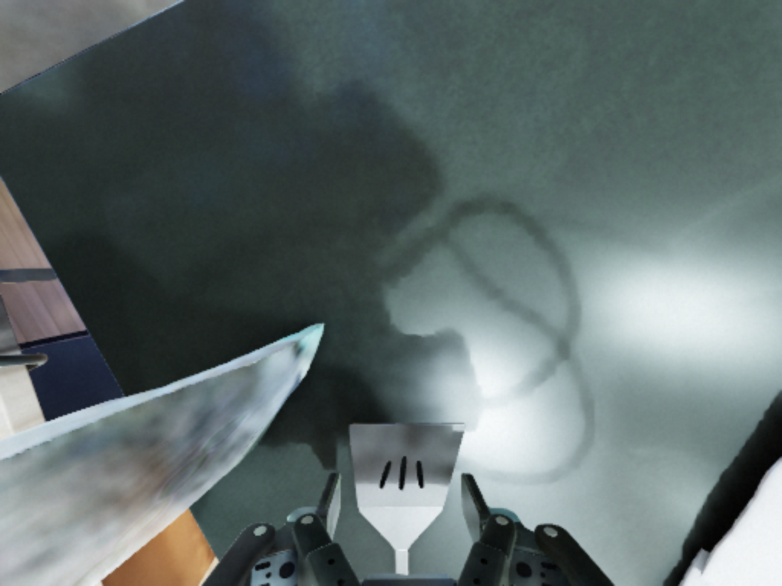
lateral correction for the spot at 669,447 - right
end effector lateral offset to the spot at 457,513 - right: 3.7 centimetres
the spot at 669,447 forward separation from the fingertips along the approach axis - 0.5 centimetres
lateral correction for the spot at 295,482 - left
